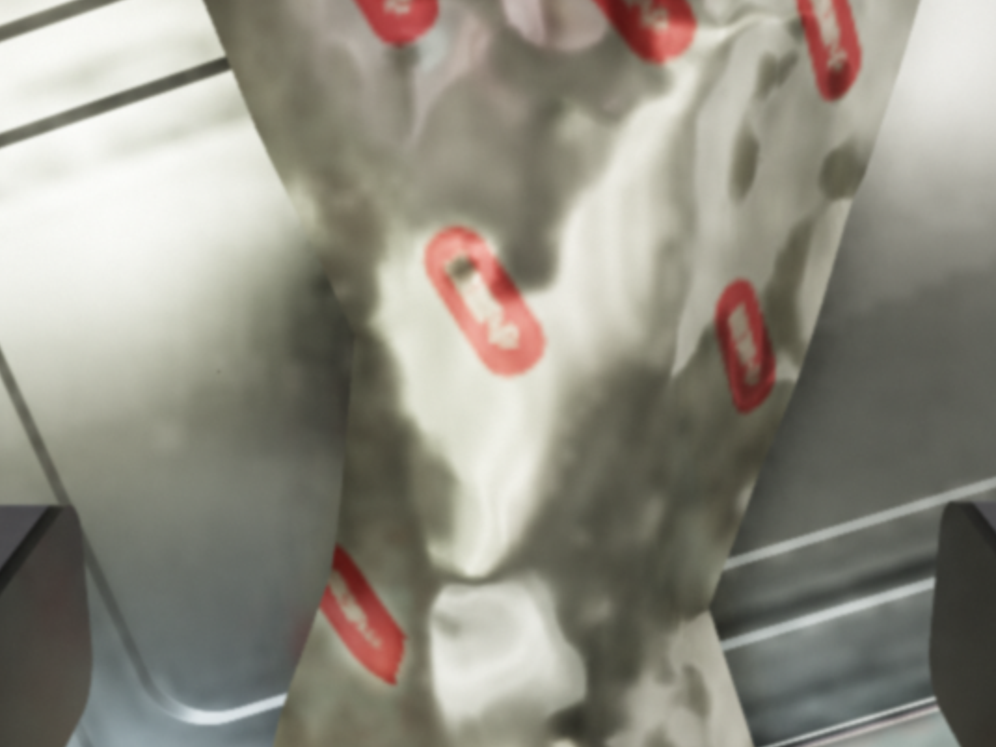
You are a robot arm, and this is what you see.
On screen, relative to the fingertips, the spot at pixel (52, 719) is lower.
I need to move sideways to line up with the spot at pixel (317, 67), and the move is 2 cm left.
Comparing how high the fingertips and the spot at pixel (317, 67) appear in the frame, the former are lower.
